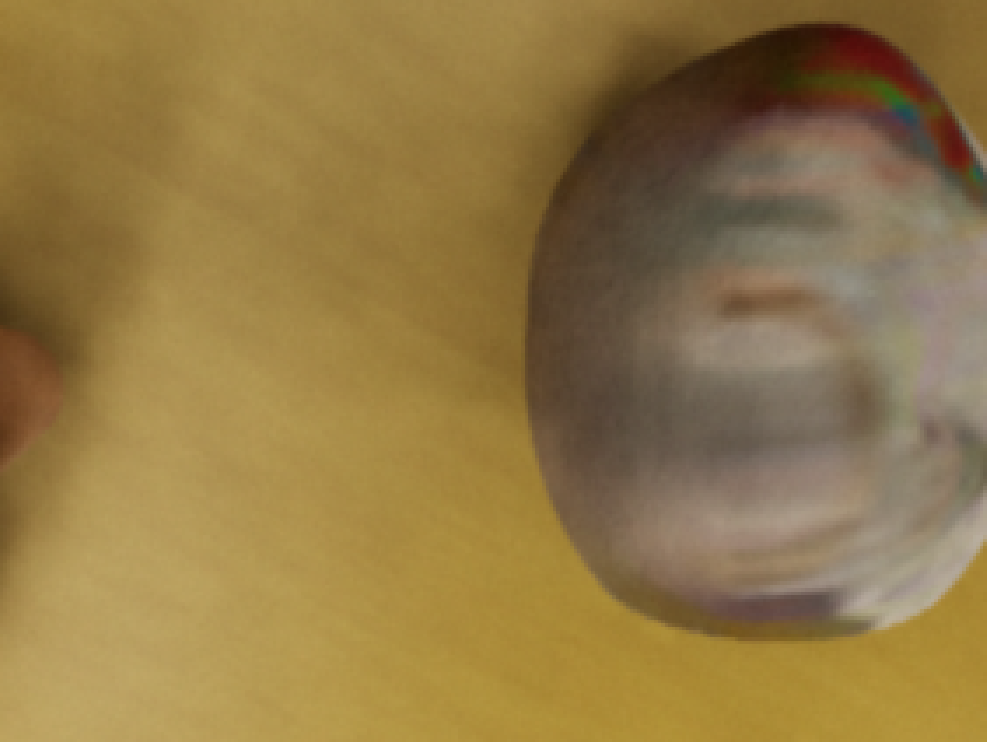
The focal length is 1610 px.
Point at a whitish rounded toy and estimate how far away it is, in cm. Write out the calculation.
Position in the image: (873, 313)
Endpoints: (782, 28), (782, 639)
Size in pixels = 639 - 28 = 611 px
True size ≈ 6.8 cm
Distance = focal length · true size / size in pixels = 1610 · 6.8 / 611 = 17.9 cm
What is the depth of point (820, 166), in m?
0.169
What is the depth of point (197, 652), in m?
0.288
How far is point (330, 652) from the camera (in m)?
0.287
